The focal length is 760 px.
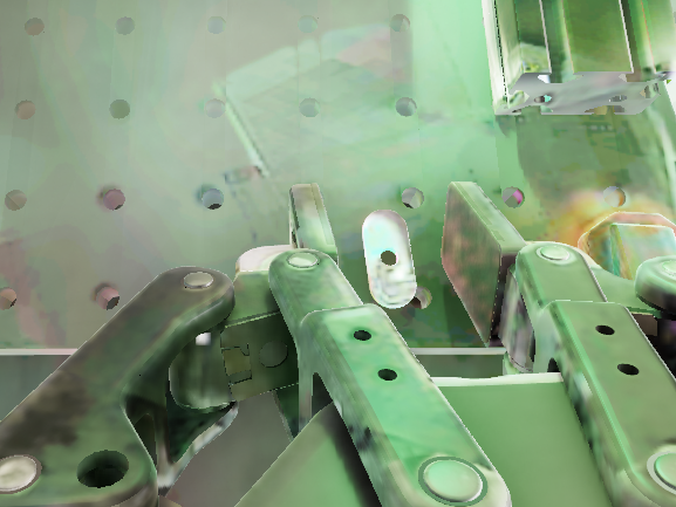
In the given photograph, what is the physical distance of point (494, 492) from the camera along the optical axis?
3.17 inches

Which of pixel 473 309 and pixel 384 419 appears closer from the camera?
pixel 384 419

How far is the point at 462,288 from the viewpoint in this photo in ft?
0.559

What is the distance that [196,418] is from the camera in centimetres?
12.9

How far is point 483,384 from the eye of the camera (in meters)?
0.110

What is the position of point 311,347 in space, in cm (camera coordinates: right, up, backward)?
(-0.4, -1.3, -10.8)

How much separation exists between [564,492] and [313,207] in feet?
0.272

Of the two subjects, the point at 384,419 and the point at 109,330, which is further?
the point at 109,330

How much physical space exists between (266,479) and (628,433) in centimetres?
4.1

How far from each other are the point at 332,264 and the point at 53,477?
6.1 cm

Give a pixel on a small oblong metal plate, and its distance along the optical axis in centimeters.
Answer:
(383, 225), 18.9 centimeters

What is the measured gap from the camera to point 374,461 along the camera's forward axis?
86mm

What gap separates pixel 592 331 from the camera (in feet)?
0.358

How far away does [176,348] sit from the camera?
0.113 metres

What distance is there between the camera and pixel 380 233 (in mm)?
188

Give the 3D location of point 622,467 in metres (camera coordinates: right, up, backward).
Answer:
(0.030, -0.022, -0.087)

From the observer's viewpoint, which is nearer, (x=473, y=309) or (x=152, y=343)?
(x=152, y=343)

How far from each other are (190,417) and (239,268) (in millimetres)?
28
